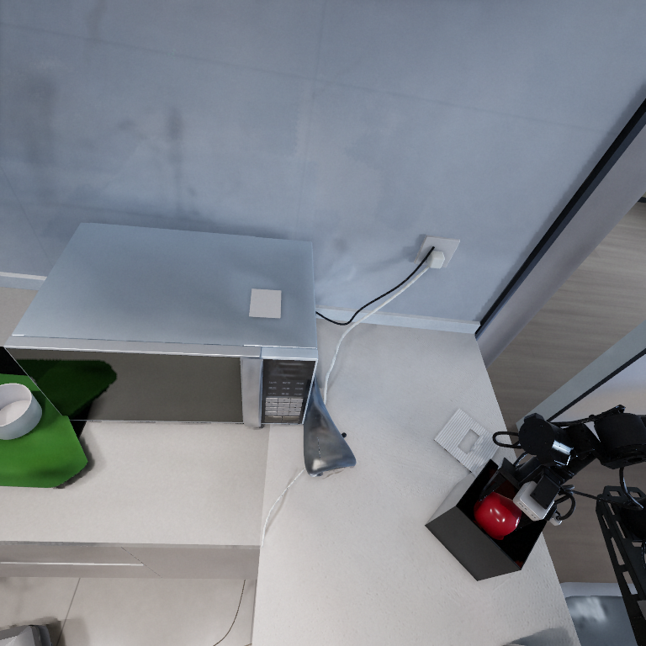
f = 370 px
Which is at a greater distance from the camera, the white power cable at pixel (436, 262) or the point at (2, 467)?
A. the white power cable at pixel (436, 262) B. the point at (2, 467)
A
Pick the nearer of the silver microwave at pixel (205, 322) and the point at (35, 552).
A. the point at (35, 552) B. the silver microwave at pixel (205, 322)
B
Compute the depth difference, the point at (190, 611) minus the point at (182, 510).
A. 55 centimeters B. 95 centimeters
A
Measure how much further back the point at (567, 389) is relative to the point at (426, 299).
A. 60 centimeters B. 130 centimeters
A
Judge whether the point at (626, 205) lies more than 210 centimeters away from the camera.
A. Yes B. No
B
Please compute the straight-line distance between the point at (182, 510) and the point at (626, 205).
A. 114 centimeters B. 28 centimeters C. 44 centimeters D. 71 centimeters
A
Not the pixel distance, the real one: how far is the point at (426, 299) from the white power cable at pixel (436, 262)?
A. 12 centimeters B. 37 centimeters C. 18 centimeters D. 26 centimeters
C
